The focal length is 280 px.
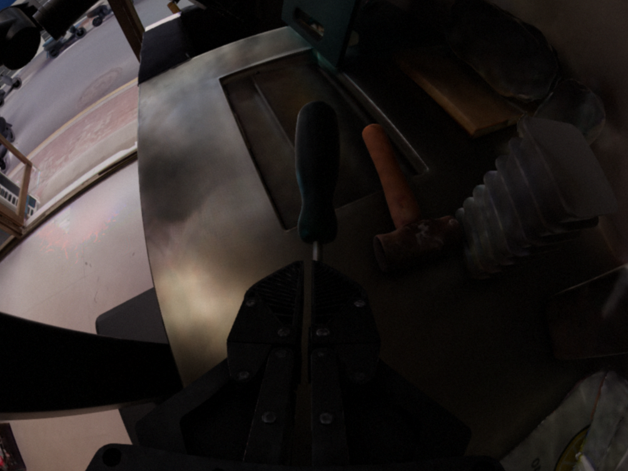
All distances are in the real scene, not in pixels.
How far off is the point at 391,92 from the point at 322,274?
31.8 centimetres

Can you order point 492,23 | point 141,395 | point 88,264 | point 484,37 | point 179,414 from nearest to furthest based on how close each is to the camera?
point 179,414, point 492,23, point 484,37, point 141,395, point 88,264

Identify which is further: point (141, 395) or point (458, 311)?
point (141, 395)

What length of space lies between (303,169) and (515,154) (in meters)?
0.140

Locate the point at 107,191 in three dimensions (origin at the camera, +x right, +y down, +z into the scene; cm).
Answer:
(-120.6, -25.6, 130.0)

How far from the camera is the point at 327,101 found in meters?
0.374

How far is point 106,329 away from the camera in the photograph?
2.431ft

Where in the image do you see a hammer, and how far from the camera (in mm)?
(413, 232), 225 mm

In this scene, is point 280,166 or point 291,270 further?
point 280,166

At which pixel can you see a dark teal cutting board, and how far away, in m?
(326,10), 0.324 m

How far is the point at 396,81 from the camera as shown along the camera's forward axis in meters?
0.353

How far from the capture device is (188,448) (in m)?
0.056

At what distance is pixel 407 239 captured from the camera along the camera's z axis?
0.730 ft

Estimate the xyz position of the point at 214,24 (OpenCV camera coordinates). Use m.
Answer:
(-0.296, -0.623, 0.618)

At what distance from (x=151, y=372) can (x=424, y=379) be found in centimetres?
62.1

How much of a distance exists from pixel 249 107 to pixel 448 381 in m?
0.409

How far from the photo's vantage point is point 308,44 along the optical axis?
407mm

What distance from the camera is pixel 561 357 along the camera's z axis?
0.597 feet

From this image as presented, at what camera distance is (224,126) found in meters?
0.332
